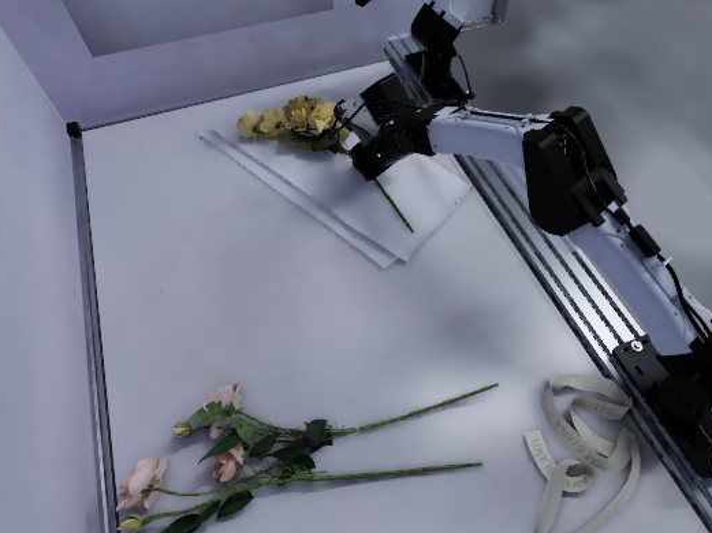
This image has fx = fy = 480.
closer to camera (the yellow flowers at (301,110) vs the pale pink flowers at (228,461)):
pale pink flowers
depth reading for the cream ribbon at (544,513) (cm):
60
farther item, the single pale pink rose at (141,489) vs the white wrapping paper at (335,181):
white wrapping paper
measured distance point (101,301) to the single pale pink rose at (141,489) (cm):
35
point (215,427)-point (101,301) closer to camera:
point (215,427)
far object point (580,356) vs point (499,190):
point (499,190)
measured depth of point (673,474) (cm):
63
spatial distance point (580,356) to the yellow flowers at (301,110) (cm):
70
